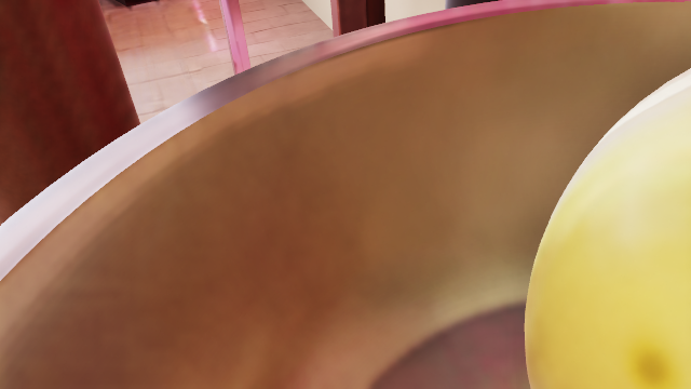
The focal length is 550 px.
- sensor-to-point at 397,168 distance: 14.0cm
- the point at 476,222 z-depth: 14.6cm
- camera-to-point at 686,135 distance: 7.5cm
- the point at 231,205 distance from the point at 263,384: 3.8cm
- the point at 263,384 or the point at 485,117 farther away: the point at 485,117
